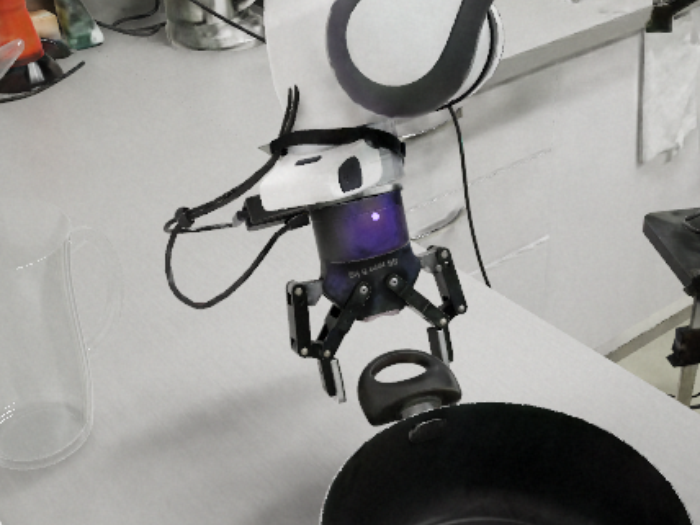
depth of the spot at pixel 435,388
[cm] Just the number.

76

distance from camera to the clear pitcher at 12,373? [cm] Just the number.

78

Depth to the spot at pixel 555,435, please. [cm] Just the number.

74

